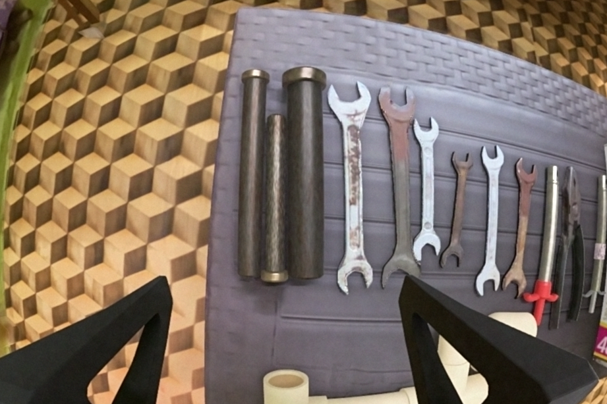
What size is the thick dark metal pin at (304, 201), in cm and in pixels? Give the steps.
Actual span ≈ 17.1 cm
Edge pixels: (304, 66), (304, 279)
Span in pixels = 279 - 66 = 213 px
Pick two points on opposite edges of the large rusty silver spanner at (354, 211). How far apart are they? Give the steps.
Actual span ≈ 15.2 cm
Edge pixels: (349, 102), (358, 271)
Span in pixels = √((358 - 349)² + (271 - 102)²) = 169 px
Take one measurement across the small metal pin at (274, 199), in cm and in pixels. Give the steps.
Actual span ≈ 14.0 cm
Edge pixels: (274, 113), (274, 282)
Span in pixels = 282 - 113 = 169 px
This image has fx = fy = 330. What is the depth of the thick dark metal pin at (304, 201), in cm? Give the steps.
Distance from the camera = focal length × actual span / span in pixels = 330 × 17.1 / 213 = 26.5 cm
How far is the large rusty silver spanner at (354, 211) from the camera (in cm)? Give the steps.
Distance from the camera = focal length × actual span / span in pixels = 330 × 15.2 / 169 = 29.7 cm
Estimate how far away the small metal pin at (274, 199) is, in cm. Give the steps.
Distance from the camera = focal length × actual span / span in pixels = 330 × 14.0 / 169 = 27.3 cm
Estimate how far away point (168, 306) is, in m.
0.114
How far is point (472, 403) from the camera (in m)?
0.246
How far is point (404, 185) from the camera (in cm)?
27.9
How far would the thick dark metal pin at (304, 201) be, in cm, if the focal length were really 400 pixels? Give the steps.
Distance from the camera = focal length × actual span / span in pixels = 400 × 17.1 / 213 = 32.1 cm
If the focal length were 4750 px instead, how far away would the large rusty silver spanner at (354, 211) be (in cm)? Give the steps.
Distance from the camera = focal length × actual span / span in pixels = 4750 × 15.2 / 169 = 427.2 cm
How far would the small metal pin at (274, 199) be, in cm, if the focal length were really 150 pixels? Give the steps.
Distance from the camera = focal length × actual span / span in pixels = 150 × 14.0 / 169 = 12.4 cm
